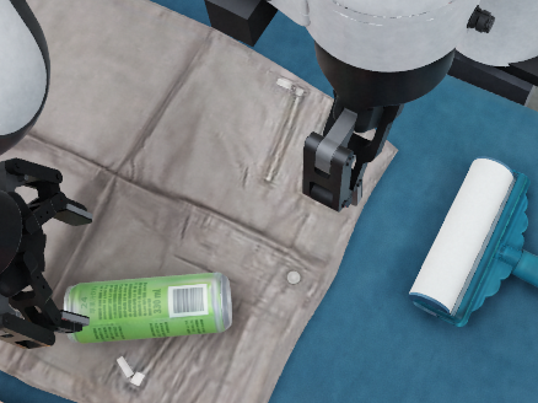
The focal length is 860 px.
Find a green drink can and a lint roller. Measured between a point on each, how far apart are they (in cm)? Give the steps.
Green drink can: pixel (177, 300), depth: about 79.0 cm
Lint roller: pixel (490, 264), depth: about 83.9 cm
Offset across the image: about 29.7 cm
Depth offset = 83.9 - 79.0 = 4.9 cm
Straight-line distance = sqrt(offset across the image^2 + depth offset^2) = sqrt(29.7^2 + 4.9^2) = 30.1 cm
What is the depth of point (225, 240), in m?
0.87
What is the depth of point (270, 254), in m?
0.86
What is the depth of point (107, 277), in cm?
85.6
